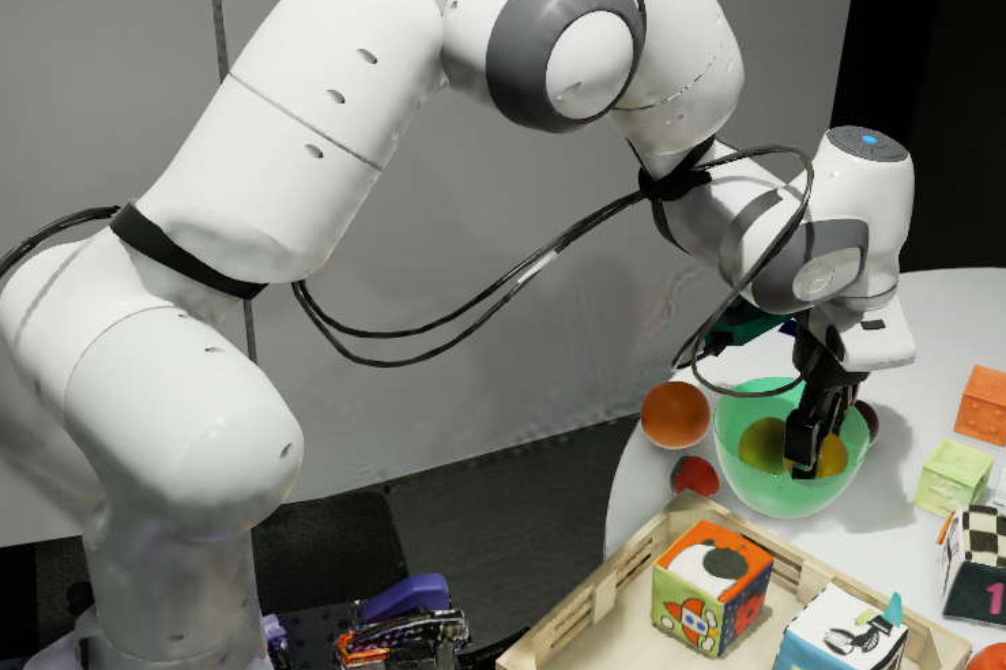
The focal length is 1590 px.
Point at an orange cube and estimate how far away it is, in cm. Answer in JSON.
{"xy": [982, 402], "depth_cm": 163.2}
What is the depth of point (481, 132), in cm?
228.9
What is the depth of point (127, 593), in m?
1.04
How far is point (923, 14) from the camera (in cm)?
251.4
